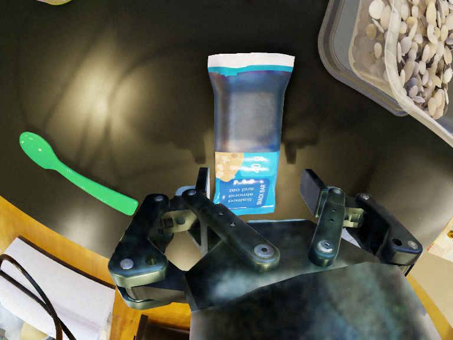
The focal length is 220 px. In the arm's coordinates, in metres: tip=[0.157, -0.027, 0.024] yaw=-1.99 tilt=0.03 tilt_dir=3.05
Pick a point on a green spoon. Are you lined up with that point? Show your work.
Green spoon: pixel (39, 151)
Where the gripper would land: (254, 171)
Offset right in the picture ~ -0.225 m
Offset up in the picture ~ 0.015 m
Picture right, in the arm's axes = (cos(yaw), sin(yaw)) = (cos(-1.99), sin(-1.99)) = (-0.407, -0.913)
Picture up, in the arm's axes = (-sin(yaw), cos(yaw)) = (0.913, -0.407)
Move = offset right * picture right + offset up * picture up = -0.225 * (-0.407, -0.913) + 0.015 * (0.913, -0.407) = (0.105, 0.199) m
Target = tip + move = (0.157, -0.027) + (0.105, 0.199) = (0.262, 0.172) m
Length of the move = sqrt(0.105**2 + 0.199**2) = 0.225 m
Lined up (within 0.02 m)? 0.225 >= 0.02, so no
